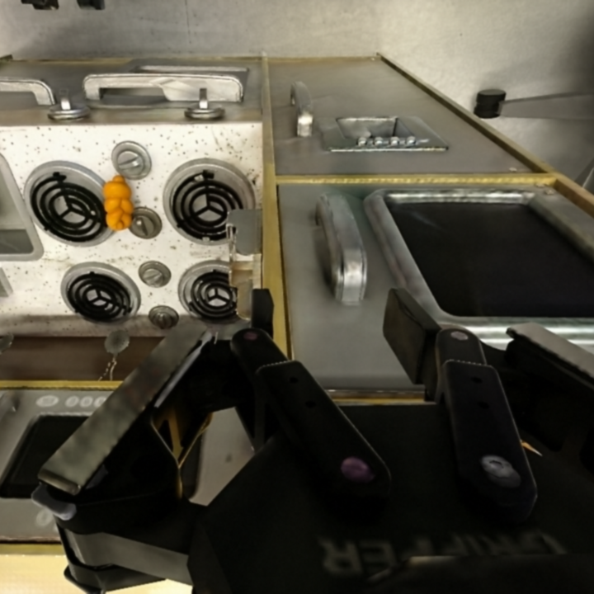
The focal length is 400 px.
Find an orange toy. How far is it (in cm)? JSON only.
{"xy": [115, 220], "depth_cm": 57.0}
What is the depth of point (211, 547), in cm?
6.5
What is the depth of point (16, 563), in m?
0.352
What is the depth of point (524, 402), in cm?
11.7
